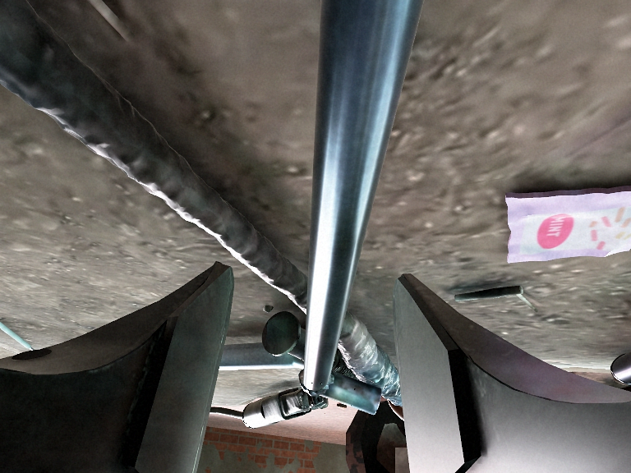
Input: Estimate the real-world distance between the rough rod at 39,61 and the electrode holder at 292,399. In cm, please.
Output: 44.7
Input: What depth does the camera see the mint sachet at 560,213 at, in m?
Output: 0.159
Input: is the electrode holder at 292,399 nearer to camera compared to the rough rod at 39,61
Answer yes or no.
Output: No
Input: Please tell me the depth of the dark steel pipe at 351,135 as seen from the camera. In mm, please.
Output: 102
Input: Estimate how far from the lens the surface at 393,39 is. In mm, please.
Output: 82
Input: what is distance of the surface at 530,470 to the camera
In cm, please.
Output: 6.0
